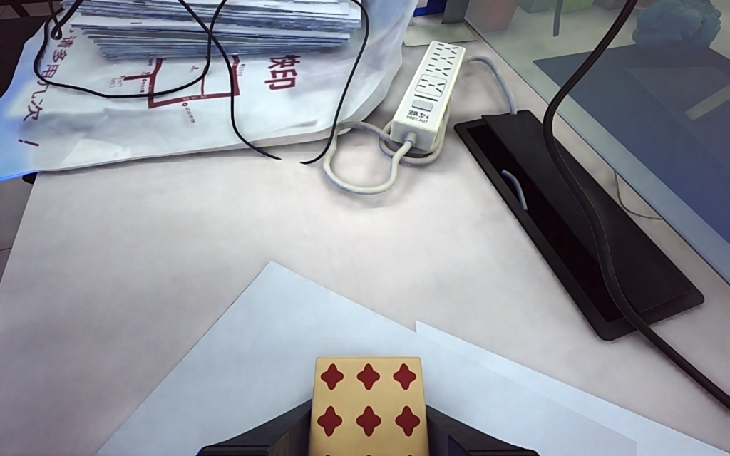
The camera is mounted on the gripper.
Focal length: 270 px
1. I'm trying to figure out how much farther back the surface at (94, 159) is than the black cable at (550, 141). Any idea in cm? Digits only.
5.1
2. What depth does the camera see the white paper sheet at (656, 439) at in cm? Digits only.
18.5
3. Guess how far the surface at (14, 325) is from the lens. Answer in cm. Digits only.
20.6
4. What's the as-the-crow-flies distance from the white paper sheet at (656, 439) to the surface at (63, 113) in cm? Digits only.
58.7
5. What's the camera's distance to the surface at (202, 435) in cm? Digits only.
17.6
